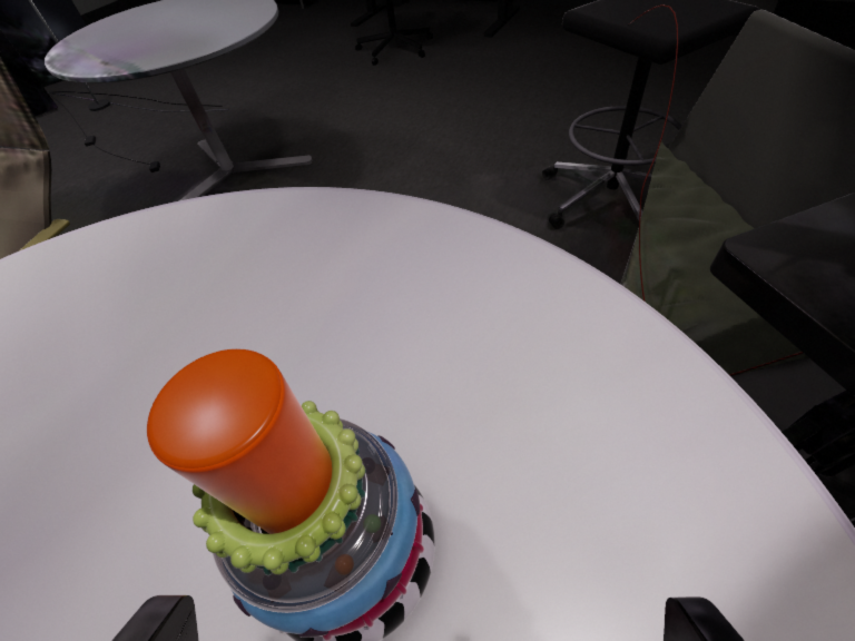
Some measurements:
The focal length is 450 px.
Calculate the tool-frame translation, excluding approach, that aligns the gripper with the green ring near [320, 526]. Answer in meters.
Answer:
0.040 m left, 0.029 m down
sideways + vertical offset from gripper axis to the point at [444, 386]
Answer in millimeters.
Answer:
13 mm right, 29 mm down
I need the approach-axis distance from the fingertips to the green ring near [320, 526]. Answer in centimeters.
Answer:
6.8 cm
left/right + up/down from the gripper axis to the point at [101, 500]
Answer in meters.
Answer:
0.229 m left, 0.098 m down
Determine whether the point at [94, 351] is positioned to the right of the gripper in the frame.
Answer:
No
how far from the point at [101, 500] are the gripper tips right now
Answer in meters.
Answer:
0.325 m
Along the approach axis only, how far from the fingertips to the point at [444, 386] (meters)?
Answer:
0.253 m
